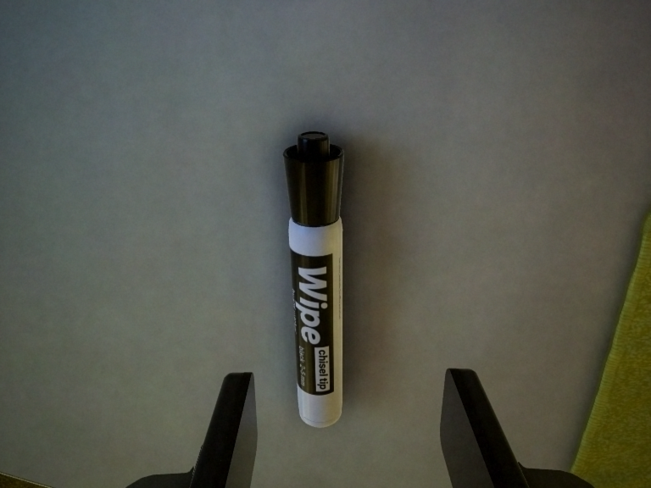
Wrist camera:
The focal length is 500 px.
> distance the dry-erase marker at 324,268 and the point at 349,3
8.3 centimetres.
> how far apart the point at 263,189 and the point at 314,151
3.0 centimetres.
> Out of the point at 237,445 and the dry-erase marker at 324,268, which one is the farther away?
The dry-erase marker at 324,268.
